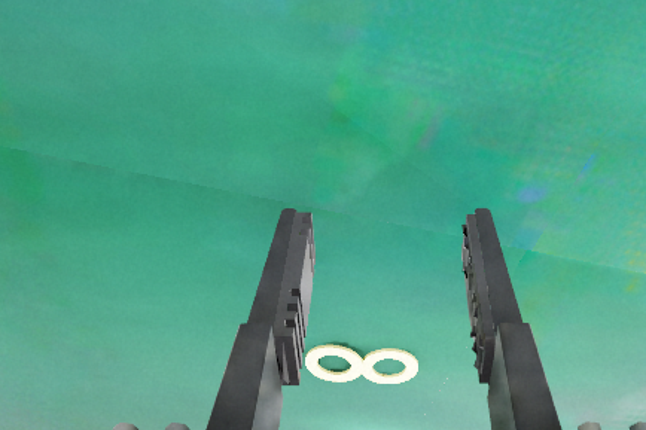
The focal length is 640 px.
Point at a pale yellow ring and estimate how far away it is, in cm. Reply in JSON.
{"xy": [356, 369], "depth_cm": 25.6}
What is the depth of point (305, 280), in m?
0.142
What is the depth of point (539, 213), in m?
0.204
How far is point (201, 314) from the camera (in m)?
0.239
